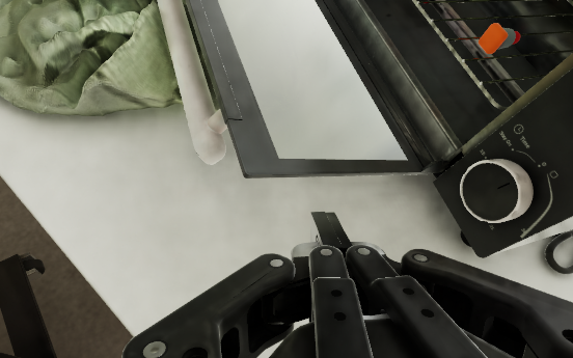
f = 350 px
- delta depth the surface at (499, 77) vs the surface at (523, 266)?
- 5.2 centimetres farther.
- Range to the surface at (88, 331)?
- I'd estimate 83.3 centimetres.
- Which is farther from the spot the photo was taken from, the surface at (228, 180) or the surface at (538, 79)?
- It's the surface at (538, 79).
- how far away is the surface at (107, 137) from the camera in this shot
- Close to 27.1 centimetres.
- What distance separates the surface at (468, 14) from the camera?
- 44.3 centimetres.
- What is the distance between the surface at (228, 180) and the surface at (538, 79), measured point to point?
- 36.1 centimetres or so.
